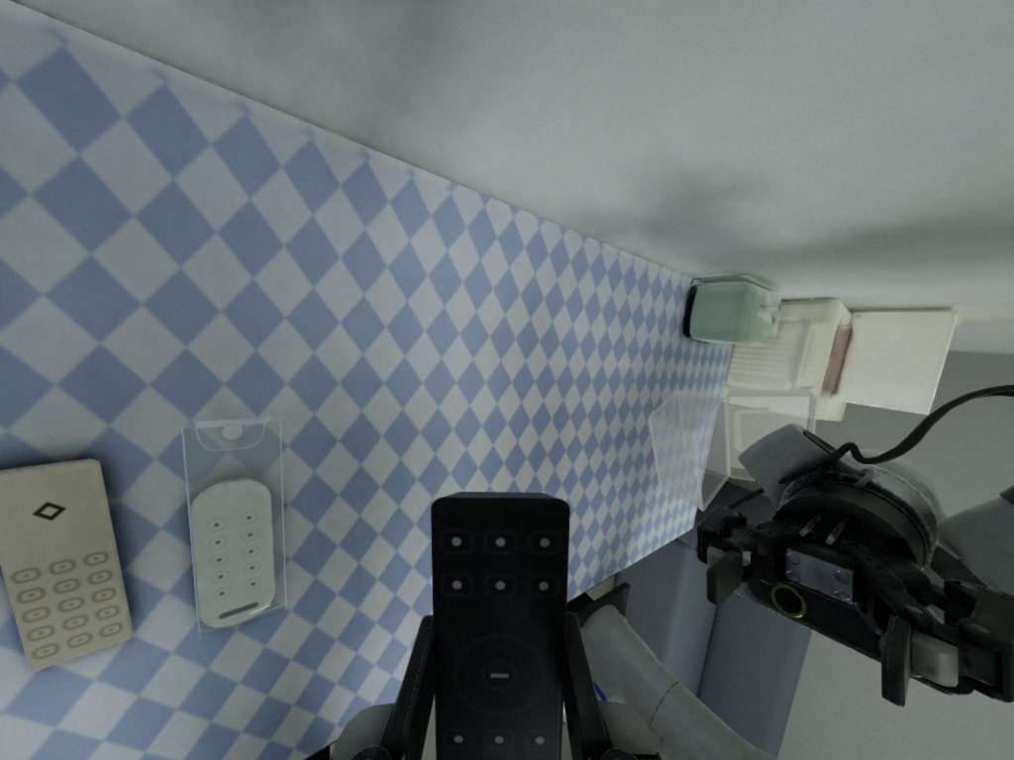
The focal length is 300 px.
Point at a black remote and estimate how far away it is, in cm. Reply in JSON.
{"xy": [492, 690], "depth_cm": 10.1}
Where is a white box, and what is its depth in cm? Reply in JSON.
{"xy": [908, 370], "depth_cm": 61.8}
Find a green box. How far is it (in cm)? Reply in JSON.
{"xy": [701, 295], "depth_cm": 55.4}
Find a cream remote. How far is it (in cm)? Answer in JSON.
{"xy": [70, 593], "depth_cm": 19.5}
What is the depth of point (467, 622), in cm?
9.8
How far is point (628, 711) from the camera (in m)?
0.08
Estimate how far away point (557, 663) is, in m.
0.10
